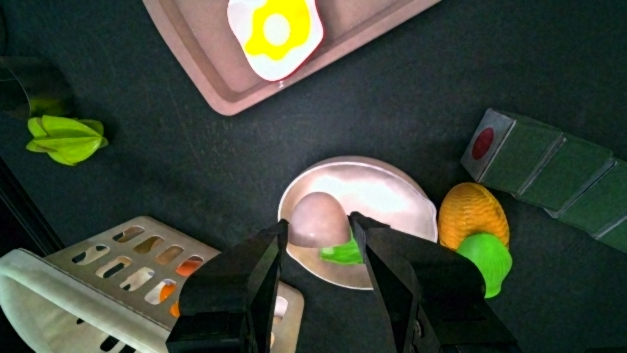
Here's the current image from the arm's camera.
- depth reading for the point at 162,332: 16.5 centimetres
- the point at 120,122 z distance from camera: 23.2 centimetres
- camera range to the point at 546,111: 13.5 centimetres
